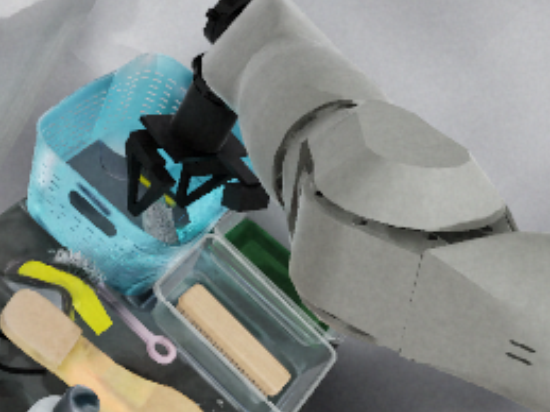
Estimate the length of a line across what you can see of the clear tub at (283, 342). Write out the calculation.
Actual size ≈ 18.7 cm
Edge pixels: (174, 264), (307, 397)
Size in pixels = sqrt((307 - 174)^2 + (397 - 264)^2) = 188 px
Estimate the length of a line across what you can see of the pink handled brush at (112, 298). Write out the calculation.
Actual size ≈ 15.5 cm
Edge pixels: (59, 248), (173, 357)
Size in pixels = sqrt((173 - 59)^2 + (357 - 248)^2) = 158 px
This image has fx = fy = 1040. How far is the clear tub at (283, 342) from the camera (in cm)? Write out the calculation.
Depth = focal length * actual size / size in pixels = 1040 * 18.7 / 188 = 103.4 cm
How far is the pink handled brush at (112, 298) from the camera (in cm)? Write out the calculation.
Depth = focal length * actual size / size in pixels = 1040 * 15.5 / 158 = 102.0 cm
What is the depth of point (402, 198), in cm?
54.6
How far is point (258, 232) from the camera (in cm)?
119.4
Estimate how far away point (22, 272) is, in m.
0.972
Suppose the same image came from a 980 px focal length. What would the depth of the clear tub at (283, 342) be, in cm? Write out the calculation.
Depth = focal length * actual size / size in pixels = 980 * 18.7 / 188 = 97.5 cm
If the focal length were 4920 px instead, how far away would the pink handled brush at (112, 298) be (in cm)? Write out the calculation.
Depth = focal length * actual size / size in pixels = 4920 * 15.5 / 158 = 482.7 cm
